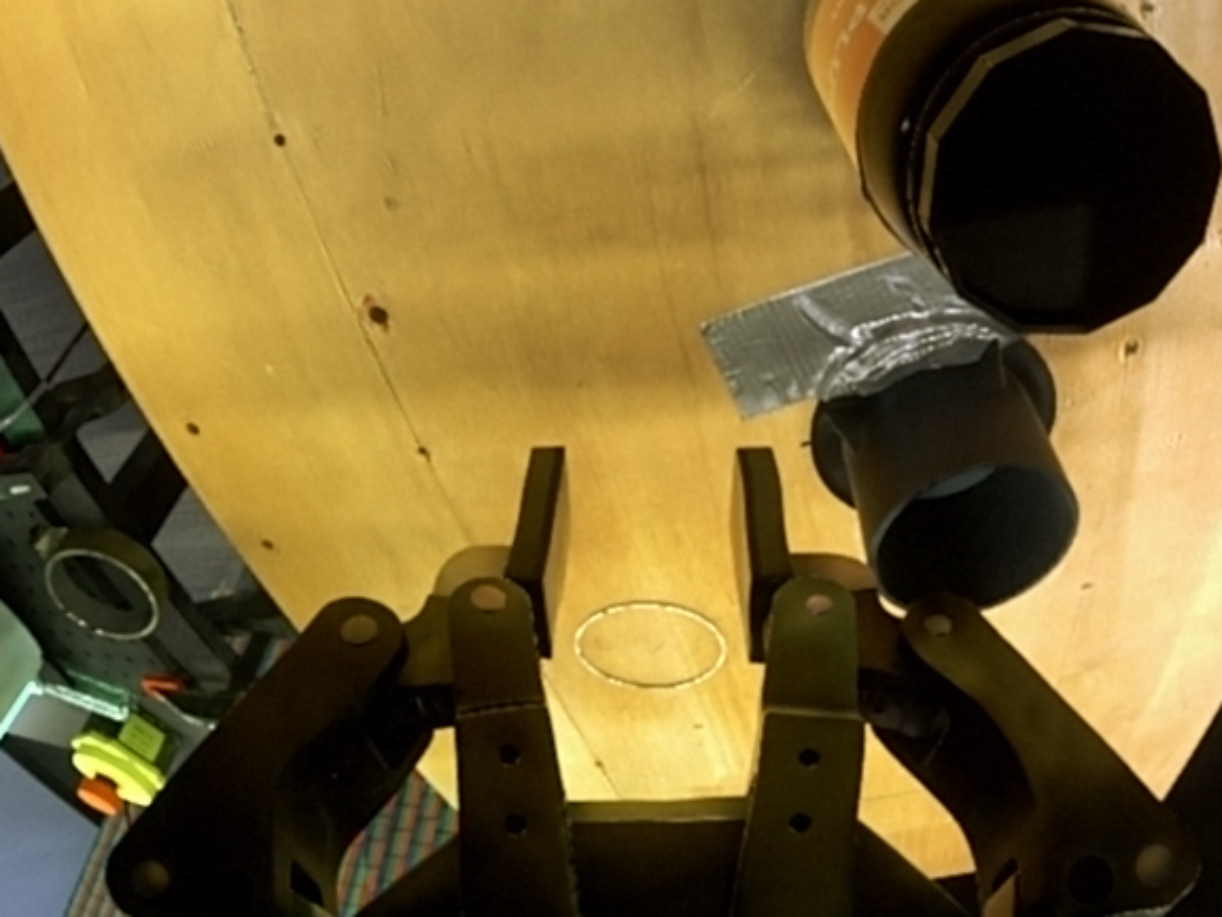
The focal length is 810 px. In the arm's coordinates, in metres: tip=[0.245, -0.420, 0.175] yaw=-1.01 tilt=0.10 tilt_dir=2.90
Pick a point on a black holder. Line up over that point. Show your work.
Black holder: at (998, 493)
Going straight down, the gripper lands at: (671, 202)
Error right in the picture ≈ 0.143 m
Error up in the picture ≈ -0.115 m
Picture right, in the arm's axes = (cos(yaw), sin(yaw)) = (cos(-1.01), sin(-1.01)) = (0.532, -0.847)
Picture up, in the arm's axes = (-sin(yaw), cos(yaw)) = (0.847, 0.532)
Move = error right × picture right + error up × picture up = 0.143 × (0.532, -0.847) + (-0.115) × (0.847, 0.532) = (-0.021, -0.182) m
Goal = tip + move = (0.245, -0.420) + (-0.021, -0.182) = (0.224, -0.602) m
Distance to move = √((-0.021)² + (-0.182)²) = 0.183 m
Lined up before the move (within 0.02 m)? 0.183 ≥ 0.02, so no
